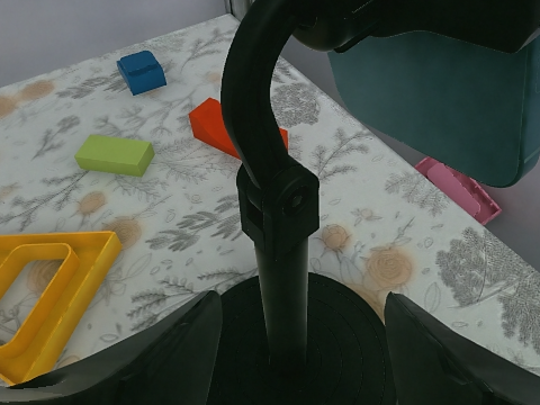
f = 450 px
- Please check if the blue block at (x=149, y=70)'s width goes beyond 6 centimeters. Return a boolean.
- false
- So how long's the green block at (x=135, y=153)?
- 5.3 centimeters
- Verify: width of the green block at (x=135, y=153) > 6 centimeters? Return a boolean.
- false
